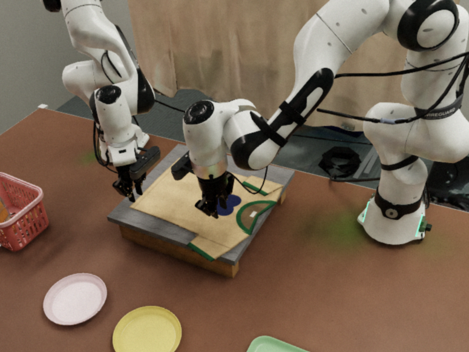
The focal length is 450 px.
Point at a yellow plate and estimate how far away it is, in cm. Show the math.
Location: (149, 343)
Edge pixels: (112, 336), (181, 336)
Span in the image = 181 - 112 = 69 px
True span: about 18.7 cm
Depth = focal length * true span / span in the image = 450 * 18.7 / 69 = 122.0 cm
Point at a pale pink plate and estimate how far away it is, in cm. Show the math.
Location: (73, 292)
Edge pixels: (45, 314), (104, 284)
Span in the image = sqrt((104 - 45)^2 + (314 - 284)^2) = 66 px
True span: about 19.0 cm
Depth = focal length * true span / span in the image = 450 * 19.0 / 66 = 129.5 cm
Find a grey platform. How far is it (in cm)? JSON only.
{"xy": [136, 230], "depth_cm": 140.6}
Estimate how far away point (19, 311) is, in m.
1.356
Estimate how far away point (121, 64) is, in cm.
158.1
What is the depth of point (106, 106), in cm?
116.6
